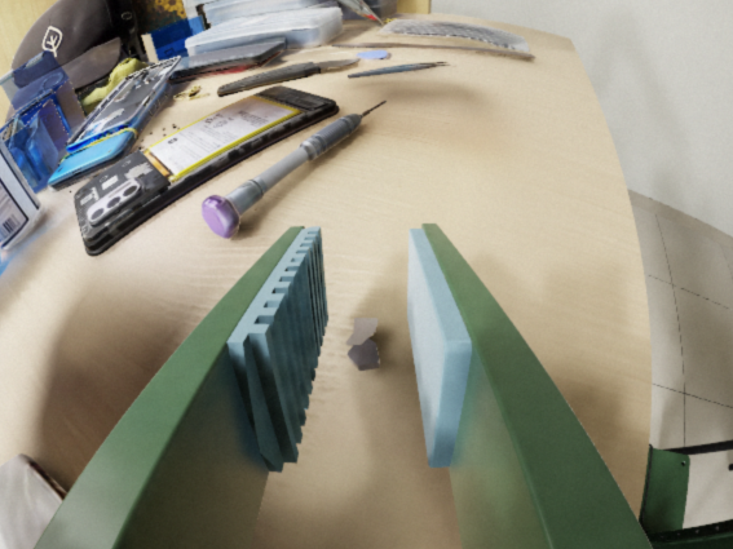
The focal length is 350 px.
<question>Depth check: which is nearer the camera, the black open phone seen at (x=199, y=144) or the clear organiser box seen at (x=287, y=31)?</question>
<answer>The black open phone</answer>
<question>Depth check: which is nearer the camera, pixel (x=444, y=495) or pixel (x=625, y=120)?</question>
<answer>Pixel (x=444, y=495)</answer>
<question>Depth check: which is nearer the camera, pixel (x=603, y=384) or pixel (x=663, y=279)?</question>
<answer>Pixel (x=603, y=384)</answer>
